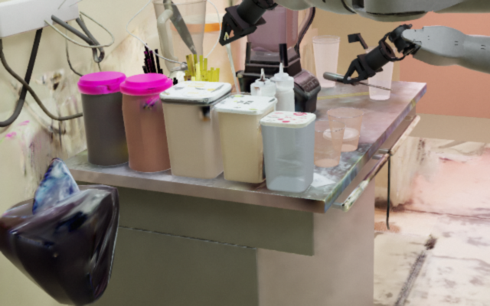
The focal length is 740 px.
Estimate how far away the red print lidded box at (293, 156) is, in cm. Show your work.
Real size ~ 11.4 cm
Edges: (264, 159), (313, 155)
Size in pixels = sqrt((313 - 264)**2 + (159 - 155)**2) = 49 px
Depth = focal length * real size / size in pixels = 740 * 11.4 / 49 = 172.2 cm
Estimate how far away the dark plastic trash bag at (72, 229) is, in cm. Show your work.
Real size ~ 26.8 cm
Edges: (31, 280), (108, 185)
Size in pixels = sqrt((108 - 31)**2 + (280 - 185)**2) = 122 px
Depth = focal length * real size / size in pixels = 740 * 26.8 / 122 = 162.6 cm
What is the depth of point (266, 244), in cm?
169.8
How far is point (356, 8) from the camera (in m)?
1.357
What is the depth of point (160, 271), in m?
1.857
